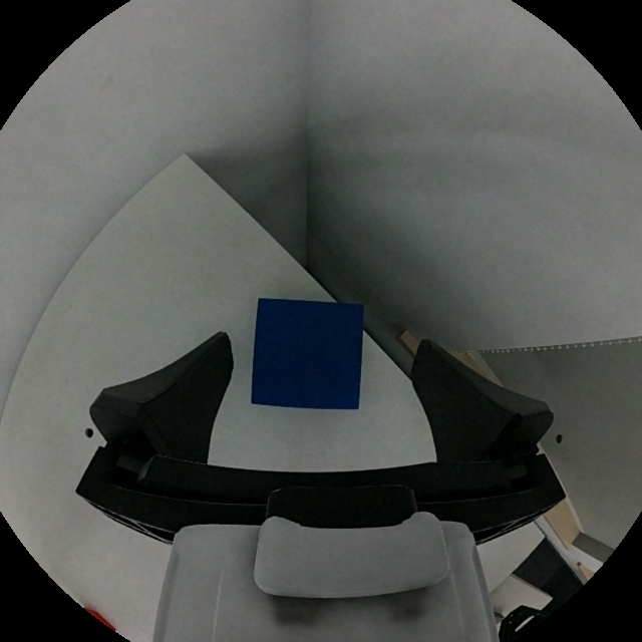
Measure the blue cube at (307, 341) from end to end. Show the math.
Real size ≈ 5.0 cm
Edge pixels: (304, 408), (310, 300)
Size in the image = sqrt((310 - 304)^2 + (408 - 300)^2) = 108 px
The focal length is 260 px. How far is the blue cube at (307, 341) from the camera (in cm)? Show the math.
Distance = focal length * real size / size in the image = 260 * 5.0 / 108 = 12.0 cm
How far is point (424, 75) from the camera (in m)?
0.120
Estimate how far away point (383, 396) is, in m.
0.165
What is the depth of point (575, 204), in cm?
10.4
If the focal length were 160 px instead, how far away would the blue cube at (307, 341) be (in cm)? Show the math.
Distance = focal length * real size / size in the image = 160 * 5.0 / 108 = 7.4 cm
